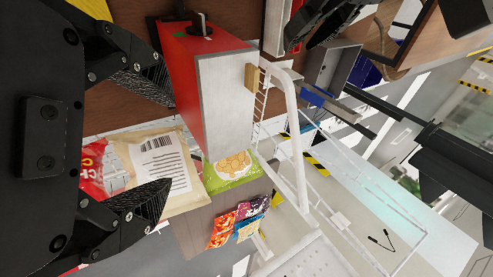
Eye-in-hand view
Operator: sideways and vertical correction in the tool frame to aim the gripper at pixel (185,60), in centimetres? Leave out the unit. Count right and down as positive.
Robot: (-0.3, -10.1)
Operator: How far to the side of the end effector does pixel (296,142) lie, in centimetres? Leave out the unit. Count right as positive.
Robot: 15.6
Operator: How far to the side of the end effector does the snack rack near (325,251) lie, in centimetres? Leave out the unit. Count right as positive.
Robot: 21.3
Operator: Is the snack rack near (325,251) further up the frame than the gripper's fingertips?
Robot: no
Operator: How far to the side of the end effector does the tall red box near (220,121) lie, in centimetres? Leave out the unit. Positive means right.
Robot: 3.4
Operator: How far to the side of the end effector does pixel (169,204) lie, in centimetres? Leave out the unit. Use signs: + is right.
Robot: -9.4
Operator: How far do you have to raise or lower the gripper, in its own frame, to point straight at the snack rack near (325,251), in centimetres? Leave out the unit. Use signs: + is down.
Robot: 21.5
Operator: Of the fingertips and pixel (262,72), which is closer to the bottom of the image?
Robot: the fingertips
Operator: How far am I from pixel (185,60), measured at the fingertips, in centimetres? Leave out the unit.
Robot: 10.5
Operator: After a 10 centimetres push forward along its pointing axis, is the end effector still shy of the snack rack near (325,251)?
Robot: yes
